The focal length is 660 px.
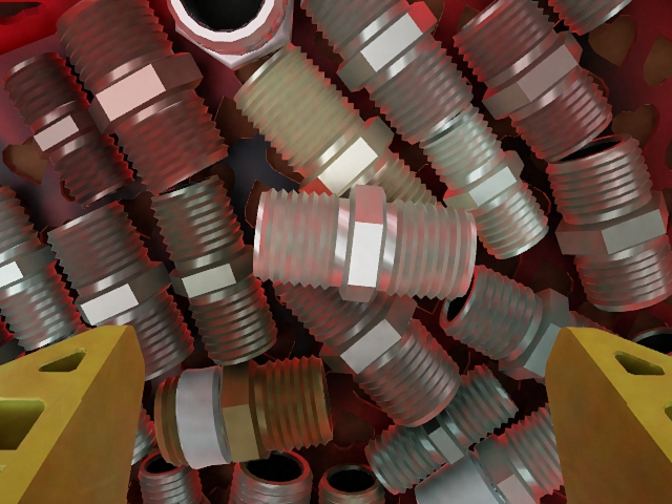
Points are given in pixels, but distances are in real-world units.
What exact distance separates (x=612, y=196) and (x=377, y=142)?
52mm

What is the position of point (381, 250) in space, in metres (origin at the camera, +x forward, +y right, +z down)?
(0.124, 0.009, 0.000)

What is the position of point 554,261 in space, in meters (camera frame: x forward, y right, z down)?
(0.168, 0.055, 0.003)

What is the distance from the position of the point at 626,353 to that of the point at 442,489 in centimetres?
8.3

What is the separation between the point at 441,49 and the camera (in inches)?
5.61

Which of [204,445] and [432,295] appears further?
[204,445]

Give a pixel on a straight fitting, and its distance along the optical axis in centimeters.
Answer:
(119, 264), 14.7 centimeters

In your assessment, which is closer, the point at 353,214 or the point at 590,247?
the point at 353,214

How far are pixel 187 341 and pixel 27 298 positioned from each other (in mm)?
38

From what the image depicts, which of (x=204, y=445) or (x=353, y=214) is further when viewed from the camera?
(x=204, y=445)

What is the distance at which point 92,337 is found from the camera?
99 mm

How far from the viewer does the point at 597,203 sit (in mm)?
145

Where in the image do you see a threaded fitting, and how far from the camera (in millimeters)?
[223,401], 150 millimeters

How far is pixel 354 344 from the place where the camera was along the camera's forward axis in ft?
0.483

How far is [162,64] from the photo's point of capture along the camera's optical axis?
13.6 cm

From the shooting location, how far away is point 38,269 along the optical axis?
0.151 meters

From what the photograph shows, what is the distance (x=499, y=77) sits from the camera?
0.467ft

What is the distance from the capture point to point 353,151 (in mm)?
139

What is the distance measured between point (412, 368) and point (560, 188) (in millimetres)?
52
